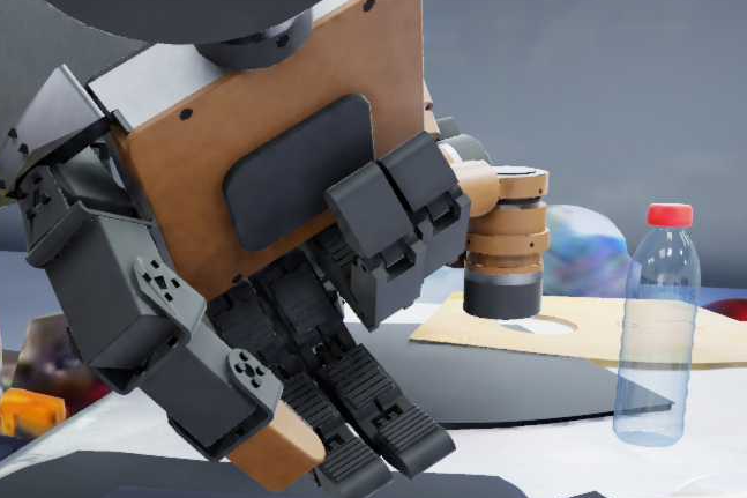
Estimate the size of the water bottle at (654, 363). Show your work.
Real size ≈ 20.6 cm
Endpoints: (647, 447), (668, 226)
Size in the image = √((668 − 647)² + (447 − 226)²) = 222 px
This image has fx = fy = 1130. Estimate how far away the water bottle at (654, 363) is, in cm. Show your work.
Depth = focal length × real size ÷ size in the image = 1130 × 20.6 ÷ 222 = 104.9 cm
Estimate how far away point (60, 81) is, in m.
0.402
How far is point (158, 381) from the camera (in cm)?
40.9
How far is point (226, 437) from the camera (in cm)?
43.3
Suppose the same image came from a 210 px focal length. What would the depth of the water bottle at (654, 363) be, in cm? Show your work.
Depth = focal length × real size ÷ size in the image = 210 × 20.6 ÷ 222 = 19.5 cm
